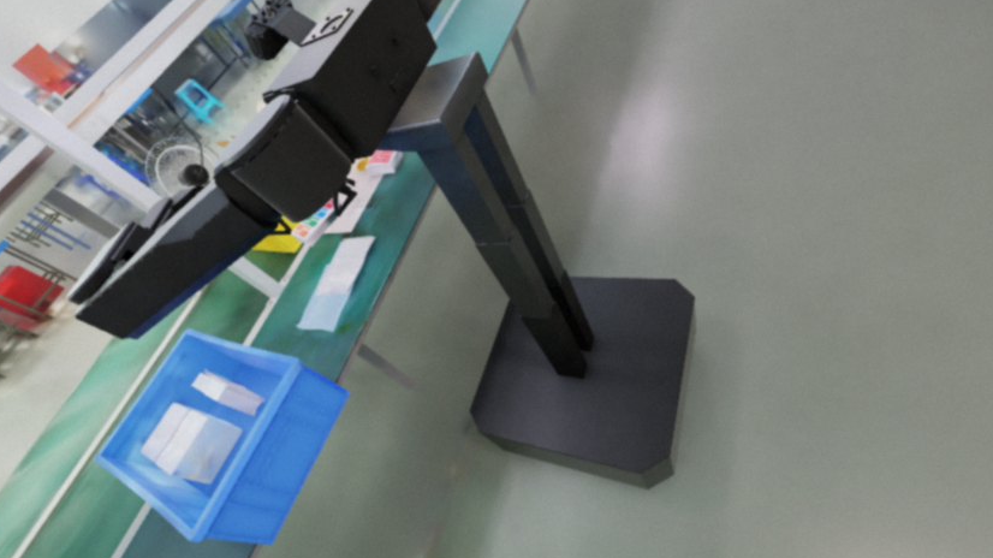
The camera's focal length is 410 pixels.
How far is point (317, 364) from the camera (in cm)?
102.5
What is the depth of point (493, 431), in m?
1.28
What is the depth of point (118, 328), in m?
0.63
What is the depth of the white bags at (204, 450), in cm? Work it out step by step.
True span ≈ 12.7 cm
Edges: (174, 433), (223, 462)
Apparent span = √((223 − 174)² + (462 − 433)²) = 57 px
Distance from the camera = focal length × true span / apparent span = 410 × 12.7 / 57 = 91.4 cm
